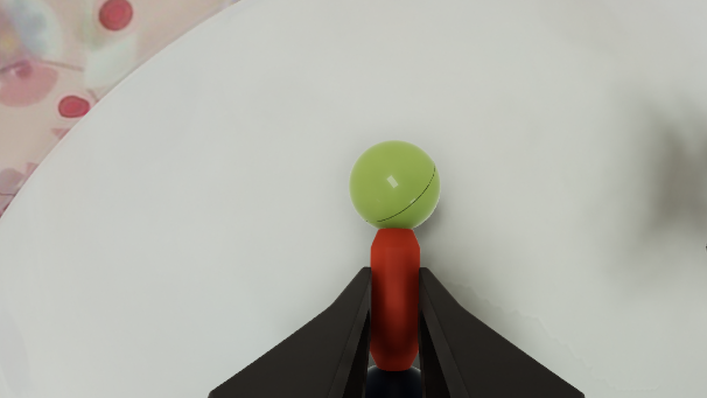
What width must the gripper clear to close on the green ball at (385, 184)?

3.3cm.

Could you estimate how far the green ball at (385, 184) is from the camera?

10.6cm.

